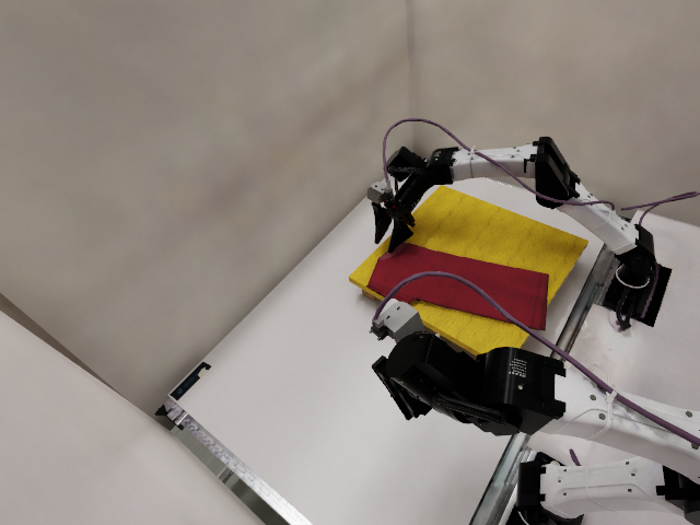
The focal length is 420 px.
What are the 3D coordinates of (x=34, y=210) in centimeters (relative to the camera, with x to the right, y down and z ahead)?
(-48.9, -8.1, 64.9)

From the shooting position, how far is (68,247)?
2.325ft

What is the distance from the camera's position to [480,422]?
43.8 centimetres

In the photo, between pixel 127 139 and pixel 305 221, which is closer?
pixel 127 139

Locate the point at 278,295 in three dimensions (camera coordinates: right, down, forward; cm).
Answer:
(-20.0, 9.3, 117.2)

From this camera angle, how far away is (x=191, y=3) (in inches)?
28.66

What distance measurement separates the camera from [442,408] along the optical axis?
0.498 meters

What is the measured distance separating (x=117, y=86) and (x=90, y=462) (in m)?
0.603

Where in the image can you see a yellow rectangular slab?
(452, 224)

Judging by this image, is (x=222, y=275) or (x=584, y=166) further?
(x=584, y=166)

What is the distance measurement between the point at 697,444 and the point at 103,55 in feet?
2.934

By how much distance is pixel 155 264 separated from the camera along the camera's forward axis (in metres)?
0.856

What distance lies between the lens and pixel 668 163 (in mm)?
1089

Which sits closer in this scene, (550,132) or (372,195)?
(372,195)

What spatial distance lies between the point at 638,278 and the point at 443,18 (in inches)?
33.76

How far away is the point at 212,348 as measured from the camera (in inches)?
42.52

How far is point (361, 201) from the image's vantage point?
1396 millimetres

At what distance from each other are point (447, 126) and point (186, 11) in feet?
3.015
